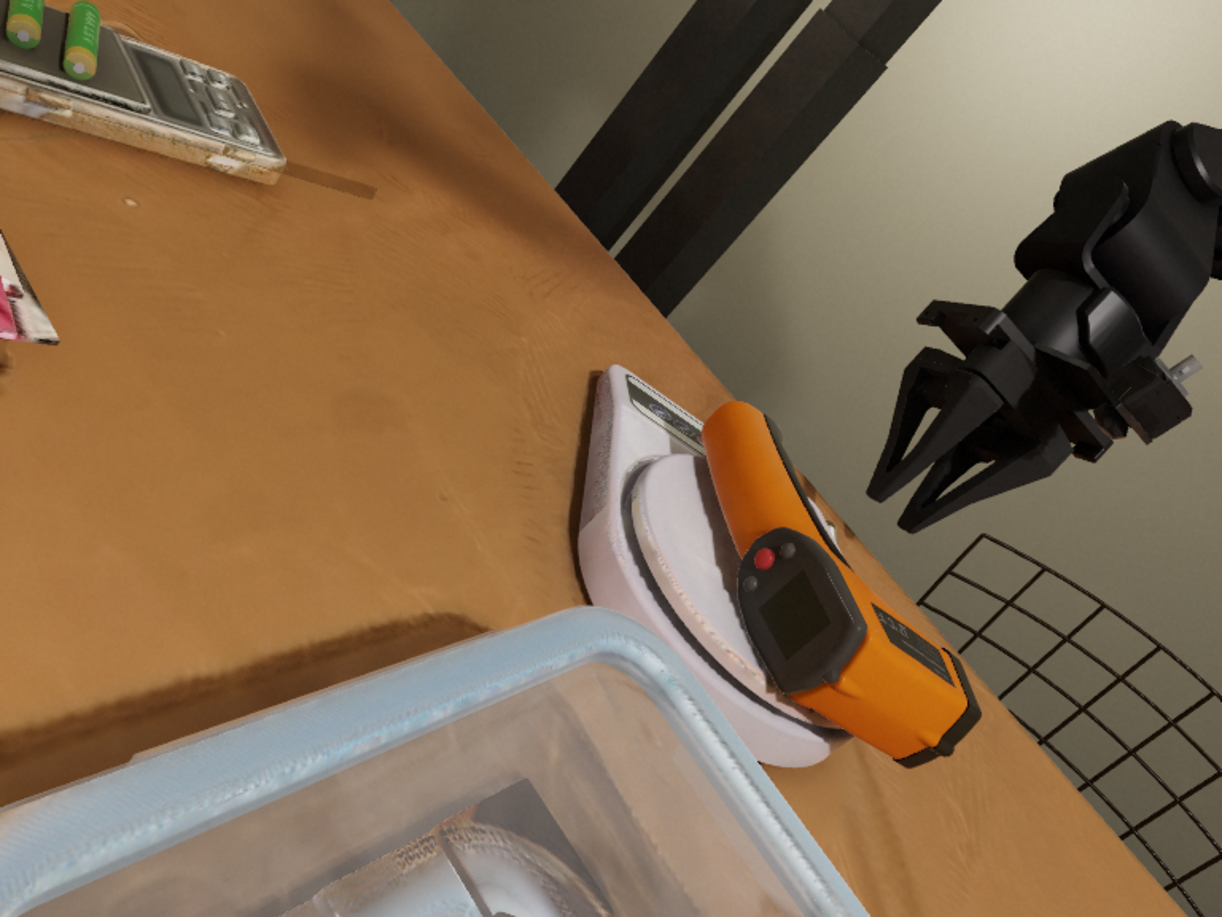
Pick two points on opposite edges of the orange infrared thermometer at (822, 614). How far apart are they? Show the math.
Physical size: about 13.5 cm
Edge pixels: (709, 468), (934, 759)
Size in the image = sqrt((934 - 709)^2 + (759 - 468)^2) = 368 px
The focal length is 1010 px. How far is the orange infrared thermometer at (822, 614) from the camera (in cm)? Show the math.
Depth = focal length * physical size / size in the image = 1010 * 13.5 / 368 = 37.1 cm
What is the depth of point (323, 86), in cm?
53.7
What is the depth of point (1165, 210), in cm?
50.0
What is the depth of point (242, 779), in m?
0.166
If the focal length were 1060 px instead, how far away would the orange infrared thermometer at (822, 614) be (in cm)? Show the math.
Depth = focal length * physical size / size in the image = 1060 * 13.5 / 368 = 38.9 cm
